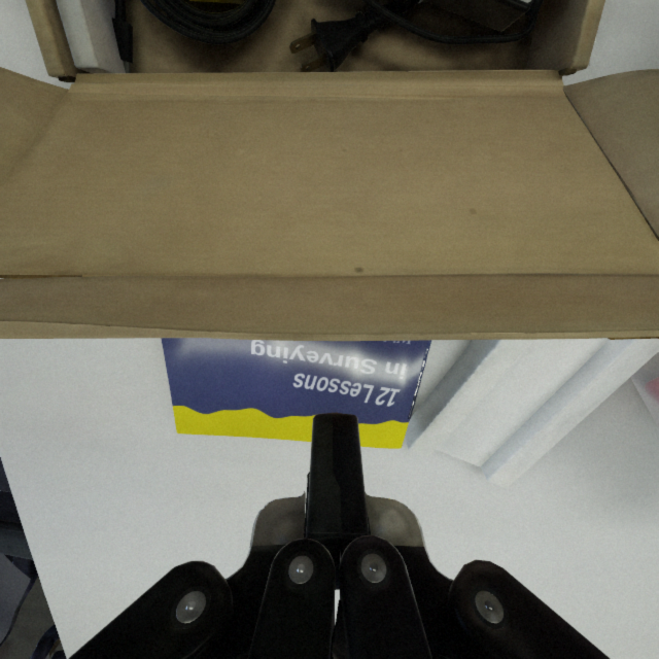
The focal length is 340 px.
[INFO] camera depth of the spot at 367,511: 75 millimeters.
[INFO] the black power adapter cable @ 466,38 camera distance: 172 millimeters.
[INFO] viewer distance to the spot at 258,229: 120 millimeters.
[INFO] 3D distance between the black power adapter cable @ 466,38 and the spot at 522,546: 514 millimeters.
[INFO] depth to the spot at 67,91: 164 millimeters.
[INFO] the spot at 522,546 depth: 418 millimeters.
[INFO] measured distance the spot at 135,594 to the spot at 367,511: 578 millimeters.
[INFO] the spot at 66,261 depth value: 113 millimeters.
